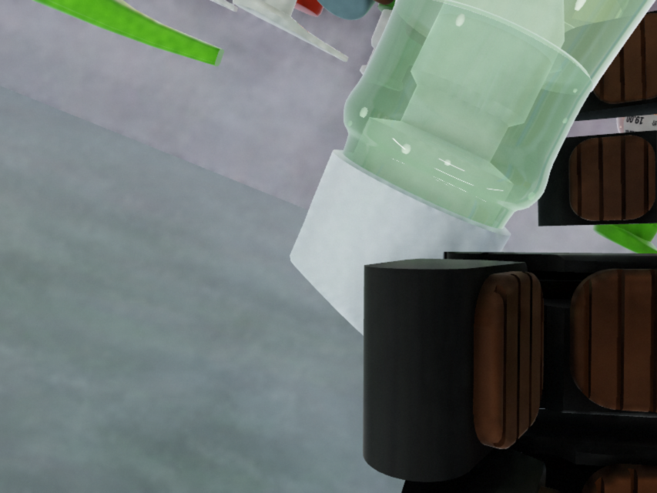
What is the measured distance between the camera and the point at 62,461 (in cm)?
8.9

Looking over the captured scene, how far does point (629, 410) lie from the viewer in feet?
0.191

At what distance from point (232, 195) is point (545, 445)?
268mm

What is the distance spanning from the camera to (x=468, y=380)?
4.5 cm

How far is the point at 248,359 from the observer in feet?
0.472

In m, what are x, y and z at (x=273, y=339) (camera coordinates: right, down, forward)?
(-0.018, 0.031, 0.160)

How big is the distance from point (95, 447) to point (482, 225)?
8.5cm

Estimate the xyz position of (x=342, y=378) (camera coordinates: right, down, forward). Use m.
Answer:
(0.005, 0.043, 0.155)

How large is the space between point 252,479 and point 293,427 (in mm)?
22

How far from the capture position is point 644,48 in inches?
3.94

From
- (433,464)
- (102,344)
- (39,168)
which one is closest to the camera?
(433,464)

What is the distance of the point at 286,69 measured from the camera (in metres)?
0.335

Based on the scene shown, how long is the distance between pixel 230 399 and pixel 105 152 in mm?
209

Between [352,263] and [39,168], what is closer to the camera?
[352,263]

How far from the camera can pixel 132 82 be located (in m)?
0.333

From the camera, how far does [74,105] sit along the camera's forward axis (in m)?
0.335

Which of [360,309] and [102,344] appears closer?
[360,309]

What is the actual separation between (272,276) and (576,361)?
0.161m

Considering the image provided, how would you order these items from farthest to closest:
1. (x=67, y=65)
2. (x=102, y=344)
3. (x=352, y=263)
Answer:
(x=67, y=65)
(x=102, y=344)
(x=352, y=263)

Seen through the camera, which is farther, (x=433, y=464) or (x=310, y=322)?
(x=310, y=322)

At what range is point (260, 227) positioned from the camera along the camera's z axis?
0.270 m

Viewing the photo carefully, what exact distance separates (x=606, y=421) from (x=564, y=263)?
0.087 feet

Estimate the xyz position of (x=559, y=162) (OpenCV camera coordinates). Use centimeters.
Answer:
(5.1, -1.9, 10.5)
